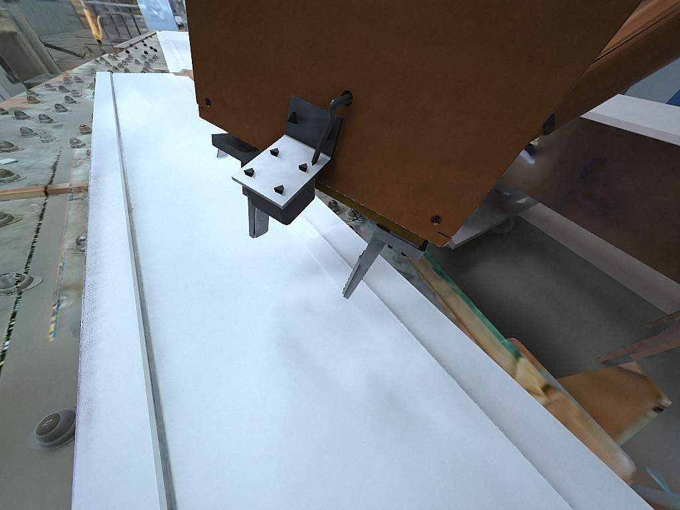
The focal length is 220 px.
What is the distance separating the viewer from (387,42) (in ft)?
0.239

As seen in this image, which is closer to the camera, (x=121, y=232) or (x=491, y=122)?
(x=491, y=122)

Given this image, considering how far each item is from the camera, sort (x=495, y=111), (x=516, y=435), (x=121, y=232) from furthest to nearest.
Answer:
(x=121, y=232) > (x=516, y=435) > (x=495, y=111)

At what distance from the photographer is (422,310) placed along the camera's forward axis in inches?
9.29

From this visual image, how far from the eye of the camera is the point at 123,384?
0.162 m

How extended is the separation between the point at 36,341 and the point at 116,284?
4.38 inches

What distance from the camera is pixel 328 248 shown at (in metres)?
0.277

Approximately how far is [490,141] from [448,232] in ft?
0.116

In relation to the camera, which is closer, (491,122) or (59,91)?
(491,122)

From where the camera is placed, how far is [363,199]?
10.4 centimetres

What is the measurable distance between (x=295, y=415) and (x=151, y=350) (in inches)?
5.34

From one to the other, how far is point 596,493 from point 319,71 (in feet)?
1.004

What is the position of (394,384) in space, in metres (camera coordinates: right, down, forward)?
(0.045, 0.106, 0.177)

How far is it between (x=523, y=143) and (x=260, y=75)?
0.358ft

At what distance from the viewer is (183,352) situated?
7.20 inches

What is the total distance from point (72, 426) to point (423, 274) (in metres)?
0.398

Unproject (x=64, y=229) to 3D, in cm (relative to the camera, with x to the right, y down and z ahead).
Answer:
(-42.6, -4.0, 33.6)

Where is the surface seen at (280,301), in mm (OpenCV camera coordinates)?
(-60, 48, 221)

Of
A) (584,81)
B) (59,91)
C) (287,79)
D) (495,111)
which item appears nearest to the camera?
(495,111)

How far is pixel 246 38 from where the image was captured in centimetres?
9.4

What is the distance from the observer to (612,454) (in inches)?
7.94

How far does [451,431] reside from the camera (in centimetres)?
15.9

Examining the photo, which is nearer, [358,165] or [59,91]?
[358,165]
